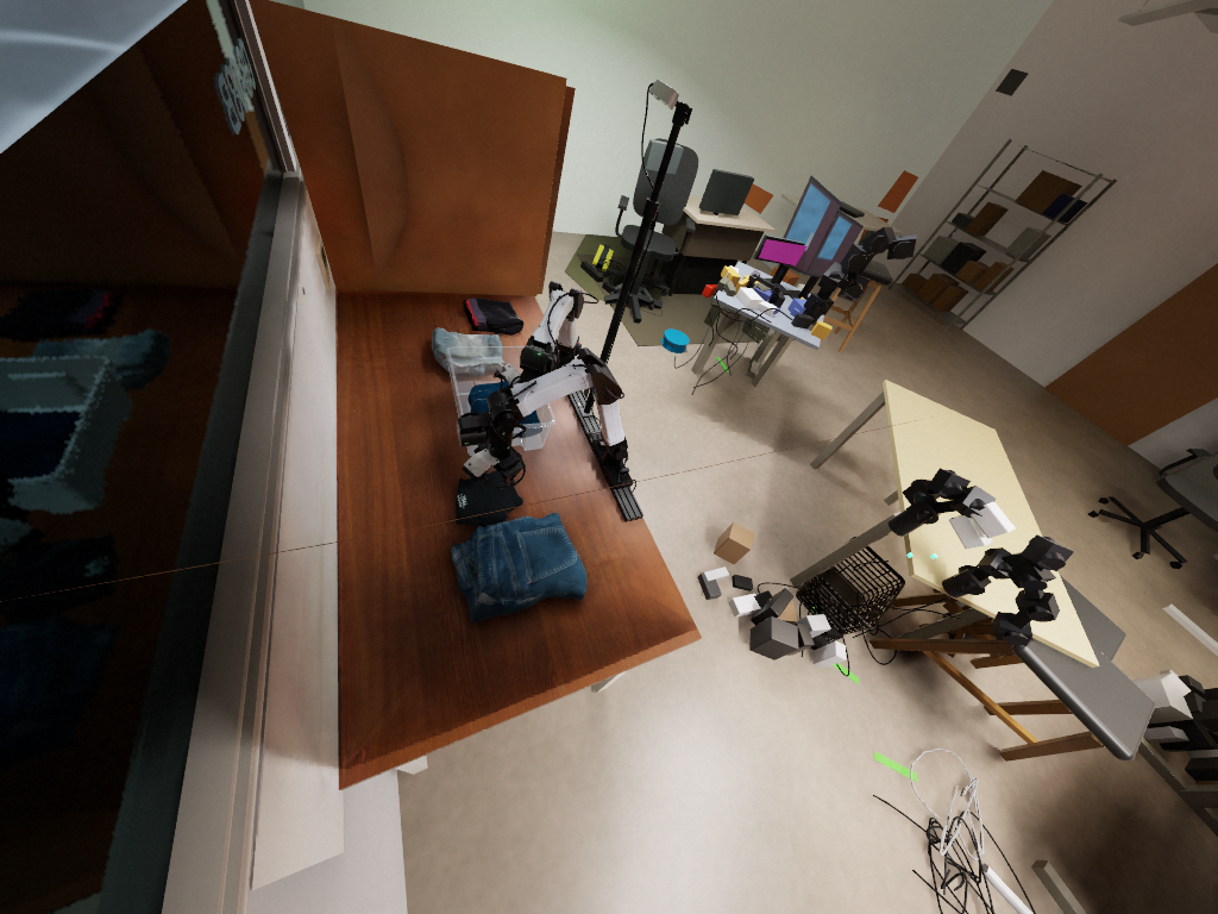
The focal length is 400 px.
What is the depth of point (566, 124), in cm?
142.0
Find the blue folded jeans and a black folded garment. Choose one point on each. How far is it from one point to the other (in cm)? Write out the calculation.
Blue folded jeans: at (488, 577), depth ≈ 94.8 cm
Black folded garment: at (501, 315), depth ≈ 168.0 cm
Gap across the image ≈ 90.0 cm
Depth gap = 168.0 - 94.8 = 73.2 cm
Distance = √(gap across the image² + depth gap²) = √(90.0² + 73.2²) = 116.0 cm
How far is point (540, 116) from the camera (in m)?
1.364
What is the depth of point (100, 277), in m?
0.404
